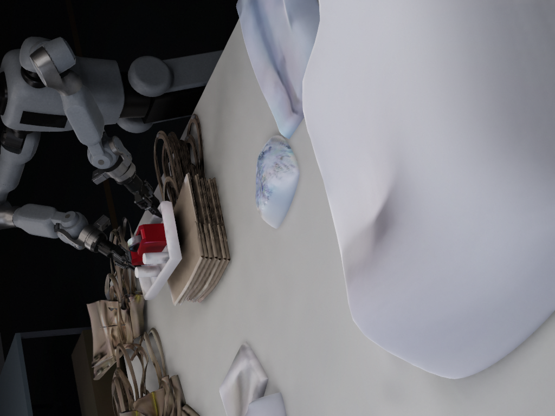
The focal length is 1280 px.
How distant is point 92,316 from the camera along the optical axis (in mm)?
5026

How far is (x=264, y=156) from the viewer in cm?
347.5

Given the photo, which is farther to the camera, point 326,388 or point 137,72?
point 137,72

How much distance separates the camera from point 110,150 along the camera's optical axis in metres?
3.785

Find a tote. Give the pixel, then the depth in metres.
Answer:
(187, 238), 3.950 metres

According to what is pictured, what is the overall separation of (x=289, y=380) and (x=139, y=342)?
1.319 m

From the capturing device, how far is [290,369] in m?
3.536

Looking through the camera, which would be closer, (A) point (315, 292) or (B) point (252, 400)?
(A) point (315, 292)

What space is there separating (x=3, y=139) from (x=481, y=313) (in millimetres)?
2313

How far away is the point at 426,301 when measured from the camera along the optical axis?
237.8 centimetres

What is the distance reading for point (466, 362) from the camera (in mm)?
2546

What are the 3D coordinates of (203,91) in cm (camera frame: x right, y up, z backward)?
(-23.6, 37.1, -407.9)

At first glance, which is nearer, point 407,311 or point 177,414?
point 407,311

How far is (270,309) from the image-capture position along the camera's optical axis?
3.646 meters

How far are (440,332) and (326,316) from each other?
89.3cm

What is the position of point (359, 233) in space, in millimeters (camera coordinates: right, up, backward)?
(165, -51, -2574)

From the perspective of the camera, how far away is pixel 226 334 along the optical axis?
398.5cm

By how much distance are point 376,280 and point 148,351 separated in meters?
2.465
